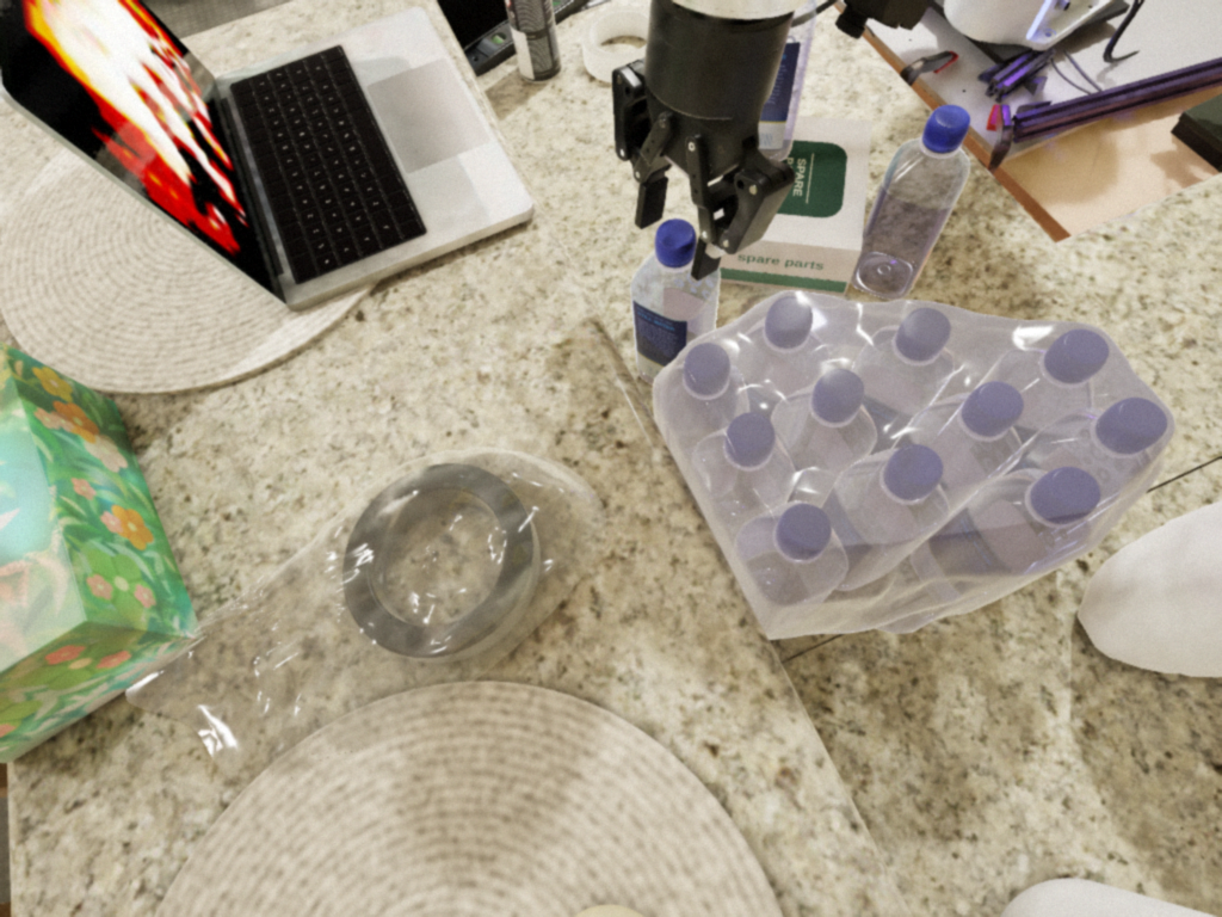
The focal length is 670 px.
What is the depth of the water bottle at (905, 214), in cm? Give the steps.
Physical size ~ 6.3 cm
Edge pixels: (874, 199), (941, 232)
Apparent size = sqrt((941 - 874)**2 + (232 - 199)**2) = 75 px
Depth = focal length * physical size / apparent size = 670 * 6.3 / 75 = 56.3 cm
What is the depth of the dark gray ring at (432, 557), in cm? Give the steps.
Physical size ~ 28.3 cm
Edge pixels: (210, 753), (566, 466)
Apparent size = sqrt((566 - 210)**2 + (753 - 466)**2) = 457 px
Depth = focal length * physical size / apparent size = 670 * 28.3 / 457 = 41.5 cm
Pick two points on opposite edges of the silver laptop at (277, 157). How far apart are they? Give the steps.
Physical size ~ 31.3 cm
Edge pixels: (71, 152), (511, 163)
Apparent size = sqrt((511 - 71)**2 + (163 - 152)**2) = 440 px
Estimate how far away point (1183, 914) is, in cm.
34.6
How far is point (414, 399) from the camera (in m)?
0.515
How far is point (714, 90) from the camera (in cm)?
35.3
